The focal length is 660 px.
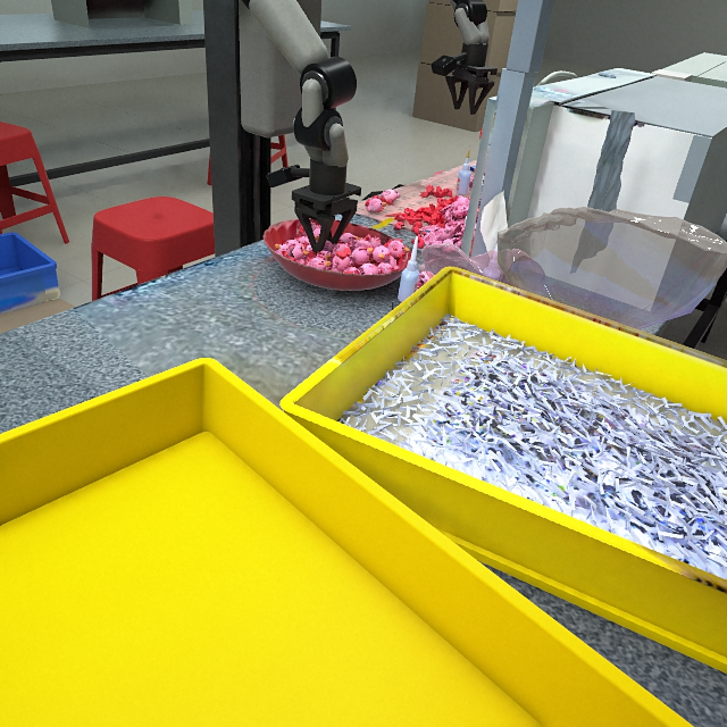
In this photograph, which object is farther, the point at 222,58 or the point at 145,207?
the point at 145,207

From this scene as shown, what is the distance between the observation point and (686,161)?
3.165 feet

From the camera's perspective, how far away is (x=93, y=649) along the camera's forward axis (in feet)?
1.644

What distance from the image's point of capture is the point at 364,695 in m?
0.488

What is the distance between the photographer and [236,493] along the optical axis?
2.134ft

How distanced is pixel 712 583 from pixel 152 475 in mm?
507

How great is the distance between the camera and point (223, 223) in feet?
5.357

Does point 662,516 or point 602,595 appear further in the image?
point 662,516

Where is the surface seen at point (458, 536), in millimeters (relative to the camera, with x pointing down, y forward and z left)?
(164, 622, -90)

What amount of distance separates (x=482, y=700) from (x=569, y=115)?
88.2 cm

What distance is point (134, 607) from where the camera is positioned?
1.753 ft

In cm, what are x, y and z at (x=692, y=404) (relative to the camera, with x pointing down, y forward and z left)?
(5.2, 83.0, -41.5)

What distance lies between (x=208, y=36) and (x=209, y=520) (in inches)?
46.80

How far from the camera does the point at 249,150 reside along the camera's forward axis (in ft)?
4.954

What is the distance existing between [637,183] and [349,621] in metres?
0.813

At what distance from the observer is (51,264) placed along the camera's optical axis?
7.682ft

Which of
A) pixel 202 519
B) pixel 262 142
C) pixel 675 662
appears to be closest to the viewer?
pixel 675 662
